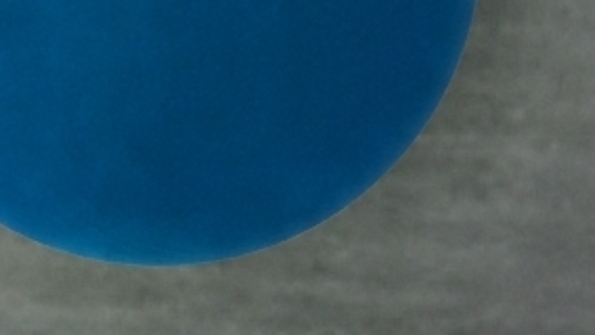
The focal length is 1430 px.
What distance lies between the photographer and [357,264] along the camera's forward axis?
0.646 ft

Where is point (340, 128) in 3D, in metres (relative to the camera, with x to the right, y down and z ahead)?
(0.004, -0.003, 0.126)

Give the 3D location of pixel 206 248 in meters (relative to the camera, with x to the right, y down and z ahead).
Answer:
(-0.009, 0.008, 0.134)

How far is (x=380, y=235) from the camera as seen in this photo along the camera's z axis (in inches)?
7.68

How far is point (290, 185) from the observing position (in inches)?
5.02

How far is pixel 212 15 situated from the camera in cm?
11.5

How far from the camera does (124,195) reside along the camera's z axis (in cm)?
12.4

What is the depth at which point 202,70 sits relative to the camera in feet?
0.382

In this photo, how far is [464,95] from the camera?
18.7 centimetres

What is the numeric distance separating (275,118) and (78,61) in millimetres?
17

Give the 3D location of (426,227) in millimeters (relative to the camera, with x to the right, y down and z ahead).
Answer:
(17, 8, 195)

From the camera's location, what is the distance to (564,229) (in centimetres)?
19.6

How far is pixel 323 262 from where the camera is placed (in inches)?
7.74
